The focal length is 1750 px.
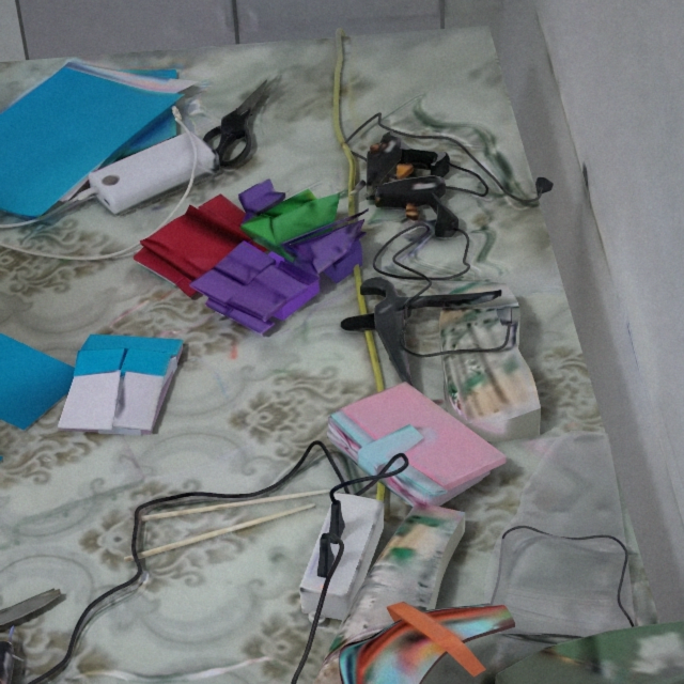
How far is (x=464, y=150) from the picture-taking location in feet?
7.288

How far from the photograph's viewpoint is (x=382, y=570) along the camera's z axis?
5.373 ft

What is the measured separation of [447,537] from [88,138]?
838mm

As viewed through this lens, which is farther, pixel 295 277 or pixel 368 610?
pixel 295 277

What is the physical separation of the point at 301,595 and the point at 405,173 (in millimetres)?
702

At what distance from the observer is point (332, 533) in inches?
63.18

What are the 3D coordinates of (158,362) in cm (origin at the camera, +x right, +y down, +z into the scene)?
(-19.9, 2.3, 190.0)

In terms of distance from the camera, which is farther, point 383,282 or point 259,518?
point 383,282

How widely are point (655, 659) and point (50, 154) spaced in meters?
1.069

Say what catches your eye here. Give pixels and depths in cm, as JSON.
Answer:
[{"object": "colorful swirled wedge", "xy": [416, 644], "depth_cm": 151.7}]

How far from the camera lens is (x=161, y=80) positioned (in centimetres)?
235.8

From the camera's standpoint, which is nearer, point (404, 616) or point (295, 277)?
point (404, 616)

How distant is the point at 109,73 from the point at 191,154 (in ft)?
0.904

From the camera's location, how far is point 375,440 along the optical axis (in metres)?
1.752

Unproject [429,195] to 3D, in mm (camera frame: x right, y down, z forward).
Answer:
(106, -178, 2119)

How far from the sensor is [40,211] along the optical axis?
2119 millimetres

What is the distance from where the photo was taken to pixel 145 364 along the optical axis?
189.7 cm

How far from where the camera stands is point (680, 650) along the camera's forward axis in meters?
1.556
